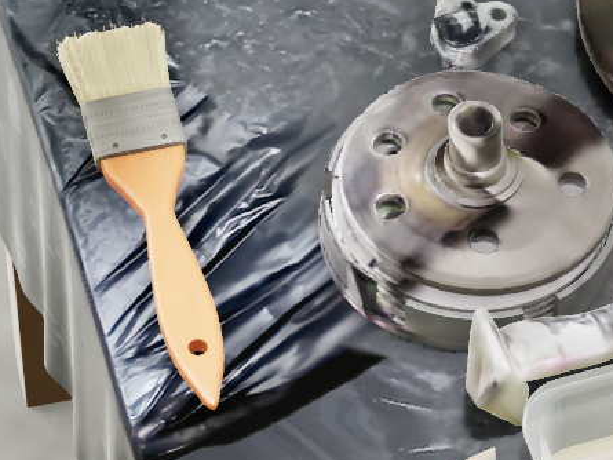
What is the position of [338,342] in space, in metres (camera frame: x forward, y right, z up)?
(1.191, 0.012, -0.044)

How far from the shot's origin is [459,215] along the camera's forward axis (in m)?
1.187

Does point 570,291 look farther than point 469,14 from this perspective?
No

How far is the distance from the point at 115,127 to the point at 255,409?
0.459 feet

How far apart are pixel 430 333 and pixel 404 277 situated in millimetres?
24

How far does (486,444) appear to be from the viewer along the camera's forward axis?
1.165 metres

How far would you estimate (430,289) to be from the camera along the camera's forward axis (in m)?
1.177

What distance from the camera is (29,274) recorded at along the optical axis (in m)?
1.377

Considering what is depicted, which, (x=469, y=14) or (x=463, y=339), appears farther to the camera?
(x=469, y=14)

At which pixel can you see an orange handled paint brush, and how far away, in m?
(143, 105), 1.243 m

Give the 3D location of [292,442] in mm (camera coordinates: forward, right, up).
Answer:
(1163, -5, -81)

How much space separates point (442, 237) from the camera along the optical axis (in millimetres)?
1180

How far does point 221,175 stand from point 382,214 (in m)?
0.077

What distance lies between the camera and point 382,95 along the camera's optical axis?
1226 mm

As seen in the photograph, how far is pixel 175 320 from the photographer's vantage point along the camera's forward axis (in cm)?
118.2

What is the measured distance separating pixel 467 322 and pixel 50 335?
0.762ft

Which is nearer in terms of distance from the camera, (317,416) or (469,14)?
(317,416)

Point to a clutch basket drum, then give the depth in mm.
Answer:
[435, 190], 1192 mm

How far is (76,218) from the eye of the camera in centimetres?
122.5
